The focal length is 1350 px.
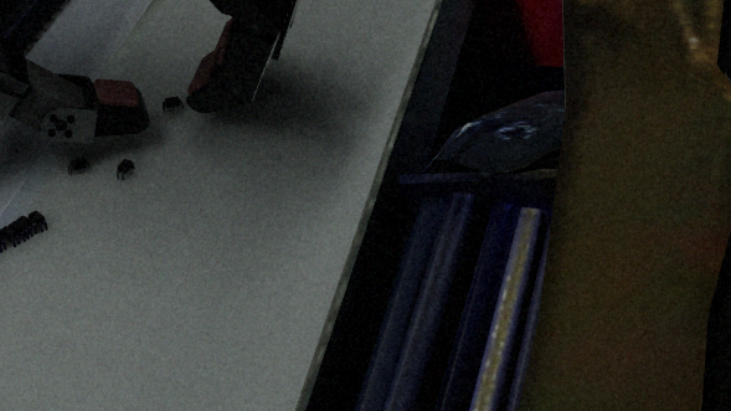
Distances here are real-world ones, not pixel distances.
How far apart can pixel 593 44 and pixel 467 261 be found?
191mm

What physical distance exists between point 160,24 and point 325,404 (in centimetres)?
37.5

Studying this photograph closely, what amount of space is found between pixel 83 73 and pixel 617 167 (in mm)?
463

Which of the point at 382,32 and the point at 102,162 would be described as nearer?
the point at 102,162

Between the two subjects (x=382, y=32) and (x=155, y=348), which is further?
(x=382, y=32)

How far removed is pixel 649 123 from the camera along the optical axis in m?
0.37

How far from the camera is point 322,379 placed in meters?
0.49

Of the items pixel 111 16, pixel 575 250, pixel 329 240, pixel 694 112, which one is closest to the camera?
pixel 575 250

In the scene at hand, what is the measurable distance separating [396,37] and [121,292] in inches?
10.40

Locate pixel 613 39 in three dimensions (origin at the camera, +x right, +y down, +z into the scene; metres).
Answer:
(0.074, -0.050, 0.406)

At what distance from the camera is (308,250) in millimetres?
622

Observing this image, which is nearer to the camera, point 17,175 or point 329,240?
point 329,240

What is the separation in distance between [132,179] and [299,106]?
106mm

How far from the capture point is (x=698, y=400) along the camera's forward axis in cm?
28.1

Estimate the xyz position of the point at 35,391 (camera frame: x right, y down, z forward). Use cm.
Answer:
(-13.4, 7.6, 54.5)

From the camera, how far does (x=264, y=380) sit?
1.808 ft

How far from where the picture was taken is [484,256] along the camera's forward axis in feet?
1.85

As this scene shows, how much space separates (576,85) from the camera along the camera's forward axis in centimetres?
38.7

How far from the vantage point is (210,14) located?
0.81m

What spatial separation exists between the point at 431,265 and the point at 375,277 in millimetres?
25

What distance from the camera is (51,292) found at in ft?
1.96

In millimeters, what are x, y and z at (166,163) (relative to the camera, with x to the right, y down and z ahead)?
(-100, -21, 679)

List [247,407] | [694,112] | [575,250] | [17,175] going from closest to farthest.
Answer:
[575,250] → [694,112] → [247,407] → [17,175]
